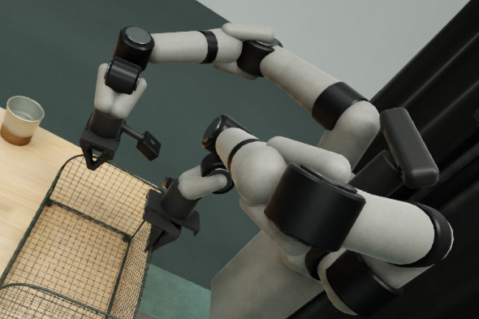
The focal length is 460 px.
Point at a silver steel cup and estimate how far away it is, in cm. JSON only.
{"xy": [28, 115], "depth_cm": 104.5}
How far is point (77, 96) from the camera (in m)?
2.27
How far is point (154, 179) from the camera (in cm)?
215.8
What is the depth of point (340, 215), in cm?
44.1
